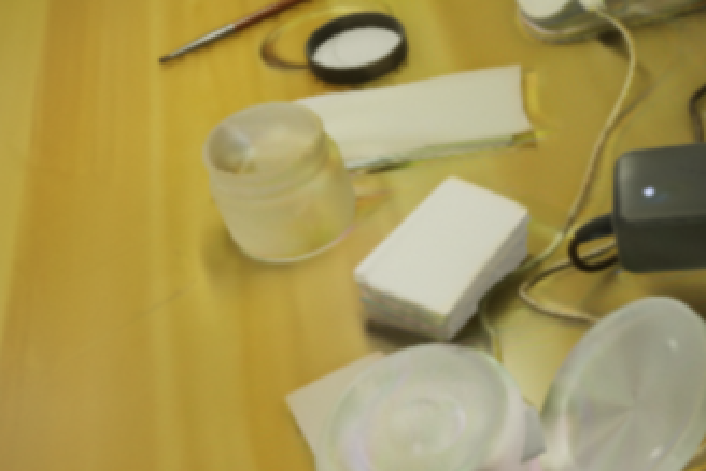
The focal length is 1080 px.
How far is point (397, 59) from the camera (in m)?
0.53
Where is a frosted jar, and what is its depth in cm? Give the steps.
Pixel: (285, 203)
Opposite edges: (245, 109), (313, 251)
Span in pixels = √((313 - 245)² + (251 - 109)²) = 157 px
True span ≈ 6.6 cm
Depth = focal length × true span / span in pixels = 1080 × 6.6 / 157 = 45.4 cm
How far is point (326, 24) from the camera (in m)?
0.56
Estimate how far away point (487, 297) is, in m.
0.41
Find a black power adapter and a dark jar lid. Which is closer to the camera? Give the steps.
Black power adapter: pixel (687, 229), depth ≈ 35.0 cm
Dark jar lid: pixel (360, 56), depth ≈ 54.5 cm
Comparison: 35.0 < 54.5
Closer: black power adapter
